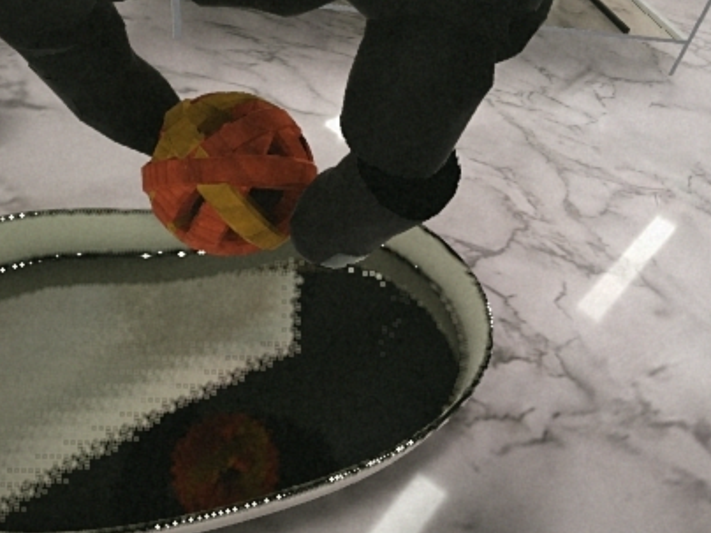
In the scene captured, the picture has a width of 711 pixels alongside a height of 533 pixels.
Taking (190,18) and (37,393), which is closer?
(37,393)

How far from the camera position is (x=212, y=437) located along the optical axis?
19.8cm

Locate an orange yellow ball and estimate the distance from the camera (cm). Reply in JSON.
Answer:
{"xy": [217, 196], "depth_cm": 14.4}

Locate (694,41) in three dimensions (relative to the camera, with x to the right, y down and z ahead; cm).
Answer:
(29.5, -19.7, 51.8)

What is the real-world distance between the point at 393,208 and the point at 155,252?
12.8 cm

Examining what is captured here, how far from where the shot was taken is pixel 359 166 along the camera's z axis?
0.486 ft

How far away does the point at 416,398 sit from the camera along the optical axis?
0.22 metres

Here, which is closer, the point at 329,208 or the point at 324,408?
the point at 329,208

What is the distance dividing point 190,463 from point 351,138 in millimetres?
119

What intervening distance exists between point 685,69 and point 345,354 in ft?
1.33

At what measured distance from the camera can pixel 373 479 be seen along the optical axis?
0.642ft

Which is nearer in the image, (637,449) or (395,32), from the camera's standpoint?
(395,32)

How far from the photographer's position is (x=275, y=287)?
0.802 feet

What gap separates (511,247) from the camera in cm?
28.4

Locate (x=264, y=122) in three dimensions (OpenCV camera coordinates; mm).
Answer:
(-21, -33, 148)

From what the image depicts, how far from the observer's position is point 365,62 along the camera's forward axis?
112 mm

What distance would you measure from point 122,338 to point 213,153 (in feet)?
0.33

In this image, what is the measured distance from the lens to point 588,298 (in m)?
0.27
